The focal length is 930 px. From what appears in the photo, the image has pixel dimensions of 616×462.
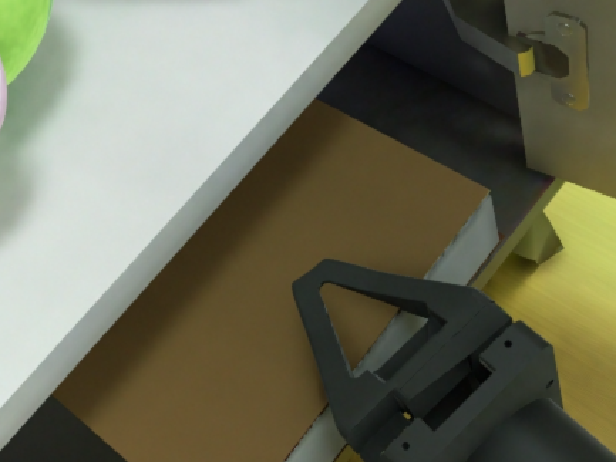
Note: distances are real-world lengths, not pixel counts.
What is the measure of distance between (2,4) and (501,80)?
0.294m

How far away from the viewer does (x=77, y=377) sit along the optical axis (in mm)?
362

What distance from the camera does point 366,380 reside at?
1.007ft

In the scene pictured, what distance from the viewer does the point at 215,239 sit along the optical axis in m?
0.374

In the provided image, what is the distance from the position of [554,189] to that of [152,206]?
26.9 centimetres

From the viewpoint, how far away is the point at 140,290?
0.306m

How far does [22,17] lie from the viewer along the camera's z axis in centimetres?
28.4

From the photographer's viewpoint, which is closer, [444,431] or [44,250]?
[444,431]

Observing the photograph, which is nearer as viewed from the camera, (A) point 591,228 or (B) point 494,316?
(B) point 494,316

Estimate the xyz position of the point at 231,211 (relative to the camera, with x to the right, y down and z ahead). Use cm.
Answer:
(-3.1, -0.8, 37.8)

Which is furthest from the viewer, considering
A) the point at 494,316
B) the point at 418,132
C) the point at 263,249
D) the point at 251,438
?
the point at 418,132

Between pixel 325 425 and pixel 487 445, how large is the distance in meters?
0.065

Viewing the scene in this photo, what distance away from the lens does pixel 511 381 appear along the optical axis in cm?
28.2

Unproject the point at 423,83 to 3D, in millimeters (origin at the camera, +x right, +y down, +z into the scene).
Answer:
(68, -88, 548)

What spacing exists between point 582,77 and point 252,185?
150mm

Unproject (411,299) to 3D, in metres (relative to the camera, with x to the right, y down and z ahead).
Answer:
(0.036, 0.024, 0.322)

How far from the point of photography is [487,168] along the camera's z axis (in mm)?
508

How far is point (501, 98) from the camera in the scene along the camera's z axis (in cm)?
51.2

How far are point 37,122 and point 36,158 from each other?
0.016 metres

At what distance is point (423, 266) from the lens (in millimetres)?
341

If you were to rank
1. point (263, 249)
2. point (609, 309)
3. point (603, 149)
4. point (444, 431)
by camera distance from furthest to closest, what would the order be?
point (609, 309) > point (603, 149) > point (263, 249) > point (444, 431)

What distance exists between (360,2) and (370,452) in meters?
0.153

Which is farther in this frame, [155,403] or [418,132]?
[418,132]
